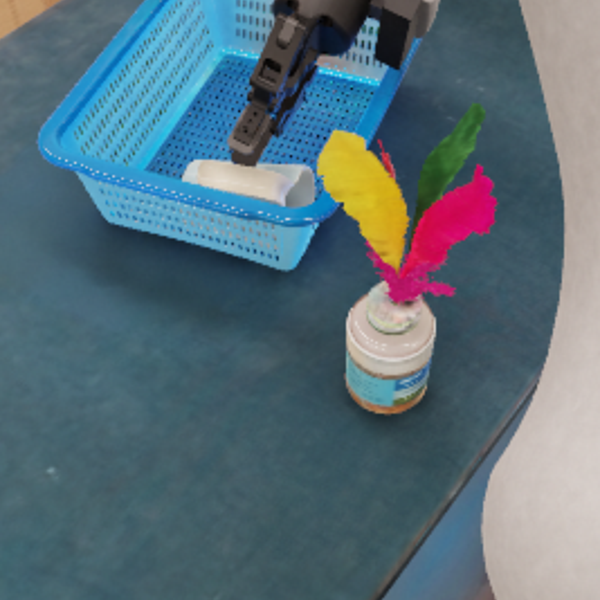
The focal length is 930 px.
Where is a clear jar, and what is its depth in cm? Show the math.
Location: (360, 380)
Opposite edges: (346, 376), (426, 387)
Size in pixels = √((426 − 346)² + (387 − 376)²) = 81 px
Actual size ≈ 6.4 cm
Depth = focal length × actual size / size in pixels = 930 × 6.4 / 81 = 73.5 cm
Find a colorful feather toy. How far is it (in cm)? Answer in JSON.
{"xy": [365, 183], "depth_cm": 56.9}
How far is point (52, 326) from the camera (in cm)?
80.4
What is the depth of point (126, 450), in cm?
73.1
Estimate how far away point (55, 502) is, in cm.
70.5
